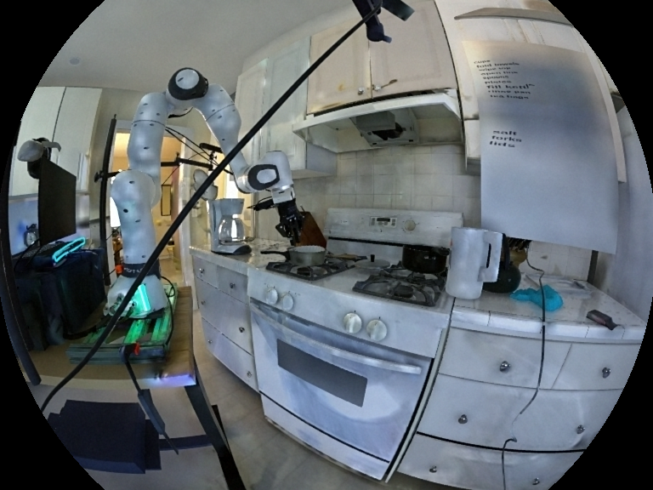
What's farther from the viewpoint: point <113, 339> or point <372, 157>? point <372, 157>
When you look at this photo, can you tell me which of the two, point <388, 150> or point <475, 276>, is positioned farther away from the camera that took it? point <388, 150>
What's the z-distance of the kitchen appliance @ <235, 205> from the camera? 1121 mm
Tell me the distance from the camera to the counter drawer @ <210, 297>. 1271 mm
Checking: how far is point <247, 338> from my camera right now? 1065 mm
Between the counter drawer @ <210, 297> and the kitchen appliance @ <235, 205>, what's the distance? 606 mm
